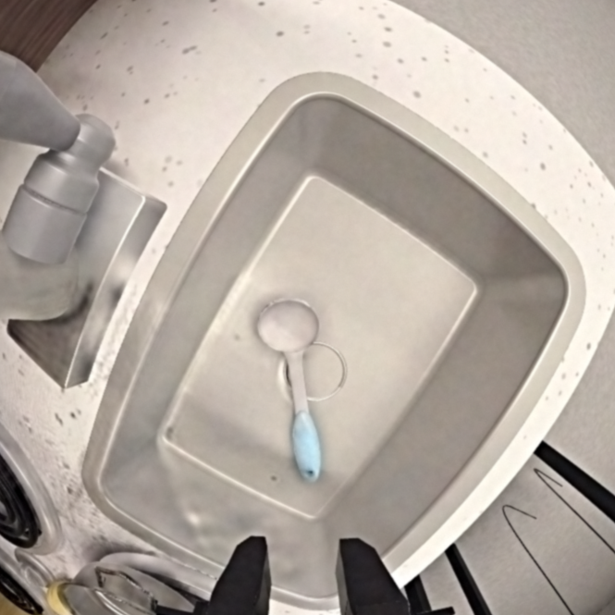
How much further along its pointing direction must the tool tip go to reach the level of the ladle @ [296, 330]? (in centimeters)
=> 9.7 centimeters.
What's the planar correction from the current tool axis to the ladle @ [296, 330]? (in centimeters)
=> You'd move 0.5 centimeters left and 7.8 centimeters up.
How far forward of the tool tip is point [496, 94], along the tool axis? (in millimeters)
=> About 32 millimeters along the axis.
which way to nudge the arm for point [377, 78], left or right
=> Point [377, 78]? right.
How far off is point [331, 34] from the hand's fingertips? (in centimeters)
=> It measures 23.3 centimeters.
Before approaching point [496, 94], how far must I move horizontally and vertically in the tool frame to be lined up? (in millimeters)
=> Go 96 millimeters right and 208 millimeters up.
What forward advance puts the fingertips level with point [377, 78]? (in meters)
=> 0.031 meters from the fingertips.
